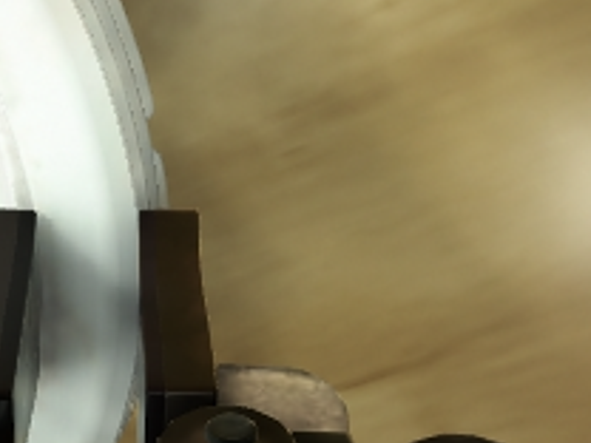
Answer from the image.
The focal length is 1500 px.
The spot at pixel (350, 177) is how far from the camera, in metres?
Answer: 0.242
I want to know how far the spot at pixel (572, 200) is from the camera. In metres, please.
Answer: 0.236
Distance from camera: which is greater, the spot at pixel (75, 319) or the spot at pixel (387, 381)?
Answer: spot at pixel (387, 381)
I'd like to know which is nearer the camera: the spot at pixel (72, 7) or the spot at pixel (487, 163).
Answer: spot at pixel (72, 7)
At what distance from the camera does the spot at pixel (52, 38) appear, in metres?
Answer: 0.153
